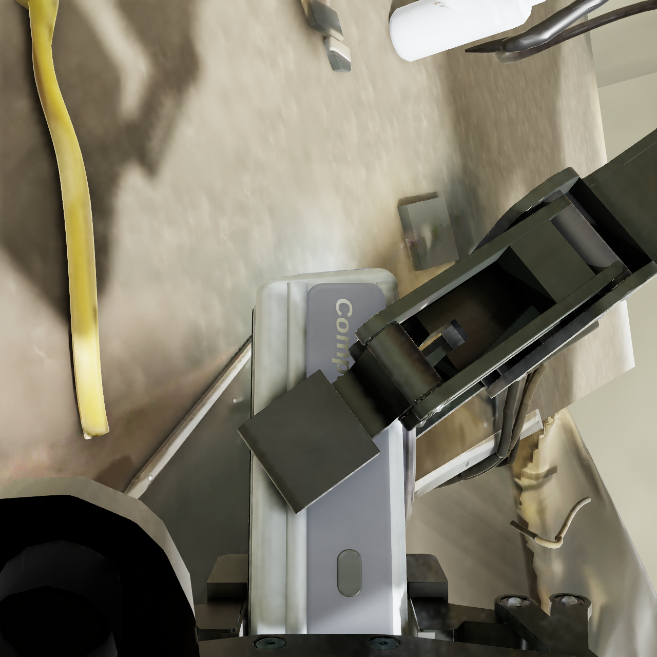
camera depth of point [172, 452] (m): 0.342
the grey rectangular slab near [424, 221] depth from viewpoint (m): 0.573
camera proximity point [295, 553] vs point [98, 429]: point [295, 553]
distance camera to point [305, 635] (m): 0.113
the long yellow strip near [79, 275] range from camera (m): 0.303
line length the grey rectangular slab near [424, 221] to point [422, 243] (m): 0.018
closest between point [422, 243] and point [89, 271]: point [89, 271]
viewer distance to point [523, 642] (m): 0.134
